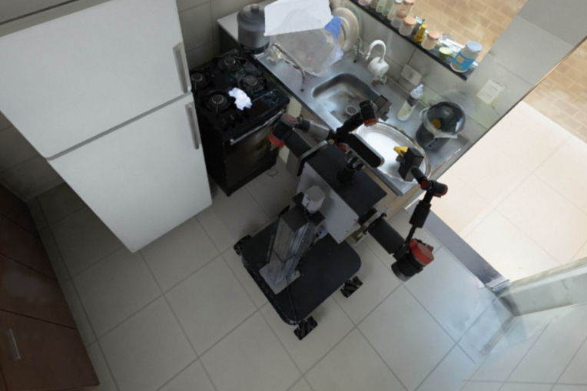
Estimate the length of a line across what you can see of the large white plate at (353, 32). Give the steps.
True size ≈ 24.4 cm
Edges: (341, 7), (352, 46)
Size in the image = sqrt((352 - 341)^2 + (46 - 7)^2) = 41 px
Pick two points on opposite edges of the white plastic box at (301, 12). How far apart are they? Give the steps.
True size ≈ 40.1 cm
Edges: (265, 19), (330, 8)
Size in the image = sqrt((330 - 265)^2 + (19 - 8)^2) = 66 px
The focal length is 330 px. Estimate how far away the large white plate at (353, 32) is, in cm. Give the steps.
Depth = focal length * true size / size in the image = 330 * 24.4 / 41 = 196.4 cm
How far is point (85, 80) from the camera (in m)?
1.130
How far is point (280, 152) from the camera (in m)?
2.642
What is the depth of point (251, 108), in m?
1.963
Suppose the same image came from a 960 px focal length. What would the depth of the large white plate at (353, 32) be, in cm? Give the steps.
Depth = focal length * true size / size in the image = 960 * 24.4 / 41 = 571.3 cm
